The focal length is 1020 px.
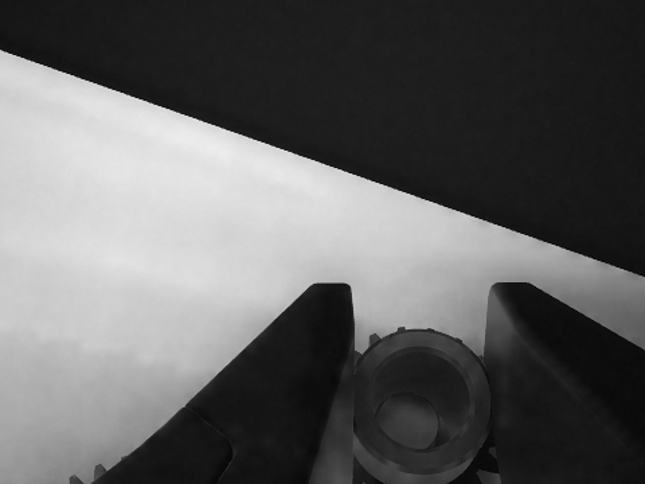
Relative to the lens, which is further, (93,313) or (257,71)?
(257,71)

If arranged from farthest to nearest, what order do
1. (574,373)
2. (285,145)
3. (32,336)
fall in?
(285,145), (32,336), (574,373)

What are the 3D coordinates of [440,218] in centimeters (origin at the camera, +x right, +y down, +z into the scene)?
(1.7, -0.3, 14.8)

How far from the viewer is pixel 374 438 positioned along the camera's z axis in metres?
0.10

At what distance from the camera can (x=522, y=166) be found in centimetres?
15.9

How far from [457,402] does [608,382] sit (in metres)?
0.04

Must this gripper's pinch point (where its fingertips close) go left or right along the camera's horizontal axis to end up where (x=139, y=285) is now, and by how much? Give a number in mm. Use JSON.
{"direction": "left", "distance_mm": 34}

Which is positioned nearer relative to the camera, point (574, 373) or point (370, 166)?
point (574, 373)

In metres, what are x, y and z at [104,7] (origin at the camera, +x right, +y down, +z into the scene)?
(-0.037, -0.040, 0.173)

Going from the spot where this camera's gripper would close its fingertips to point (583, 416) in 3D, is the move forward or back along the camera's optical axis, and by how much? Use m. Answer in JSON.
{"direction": "back", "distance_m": 0.033}

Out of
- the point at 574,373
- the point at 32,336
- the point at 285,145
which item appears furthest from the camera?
the point at 285,145

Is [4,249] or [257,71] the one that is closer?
[4,249]

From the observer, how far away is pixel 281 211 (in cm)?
14.8

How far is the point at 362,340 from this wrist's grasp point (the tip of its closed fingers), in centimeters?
3.0

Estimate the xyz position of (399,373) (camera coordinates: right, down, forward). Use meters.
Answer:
(0.009, 0.015, 0.115)

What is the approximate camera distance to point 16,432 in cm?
13.5

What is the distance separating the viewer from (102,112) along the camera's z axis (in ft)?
0.51

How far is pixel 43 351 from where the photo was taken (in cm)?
13.9

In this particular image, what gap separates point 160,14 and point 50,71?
23 mm

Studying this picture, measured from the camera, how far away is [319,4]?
173 millimetres

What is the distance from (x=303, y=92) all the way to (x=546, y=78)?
0.04 m

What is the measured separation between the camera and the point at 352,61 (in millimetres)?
168

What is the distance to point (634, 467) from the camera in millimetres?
69

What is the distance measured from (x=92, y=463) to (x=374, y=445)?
46mm

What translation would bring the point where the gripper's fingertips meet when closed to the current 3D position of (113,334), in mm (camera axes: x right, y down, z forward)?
(-37, 3, 30)

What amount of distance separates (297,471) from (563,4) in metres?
0.13
